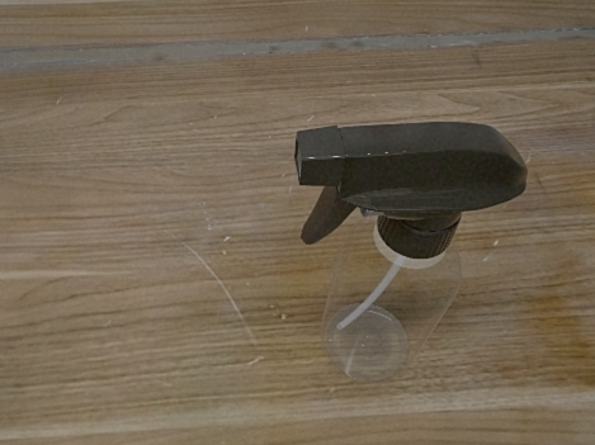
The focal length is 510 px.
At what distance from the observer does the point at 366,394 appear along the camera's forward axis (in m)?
0.313

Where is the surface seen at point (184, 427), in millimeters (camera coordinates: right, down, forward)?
(-66, 119, 293)

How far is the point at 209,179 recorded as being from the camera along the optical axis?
405 millimetres

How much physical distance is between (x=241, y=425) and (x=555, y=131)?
360 mm

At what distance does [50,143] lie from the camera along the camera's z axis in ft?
1.368

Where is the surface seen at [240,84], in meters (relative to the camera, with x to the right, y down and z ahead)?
(-0.053, -0.128, 0.475)

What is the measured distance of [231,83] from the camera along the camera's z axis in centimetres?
47.5

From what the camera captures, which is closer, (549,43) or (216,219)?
(216,219)

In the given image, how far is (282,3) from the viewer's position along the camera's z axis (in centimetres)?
55.7

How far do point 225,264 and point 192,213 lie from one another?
2.05 inches

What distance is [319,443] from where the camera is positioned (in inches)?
11.59

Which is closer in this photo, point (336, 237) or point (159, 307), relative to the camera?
point (159, 307)

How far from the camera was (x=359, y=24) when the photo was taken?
0.540 m

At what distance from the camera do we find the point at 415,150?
17.9 cm

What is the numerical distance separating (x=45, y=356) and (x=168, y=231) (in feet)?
0.385

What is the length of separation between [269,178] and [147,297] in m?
0.135

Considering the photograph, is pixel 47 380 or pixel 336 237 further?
pixel 336 237
